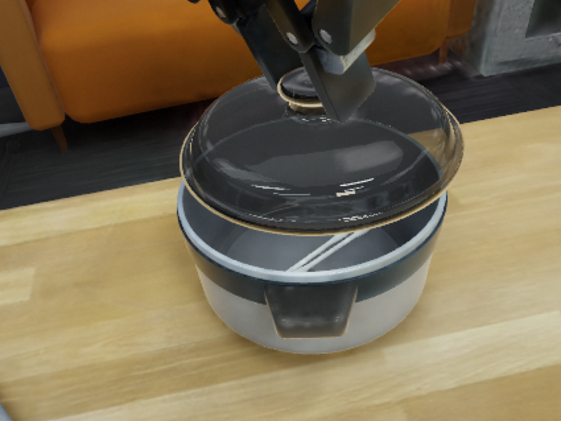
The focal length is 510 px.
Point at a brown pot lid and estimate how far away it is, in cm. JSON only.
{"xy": [384, 178], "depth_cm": 18.3}
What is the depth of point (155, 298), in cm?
27.6
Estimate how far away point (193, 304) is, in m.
0.27
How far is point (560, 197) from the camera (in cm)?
30.3
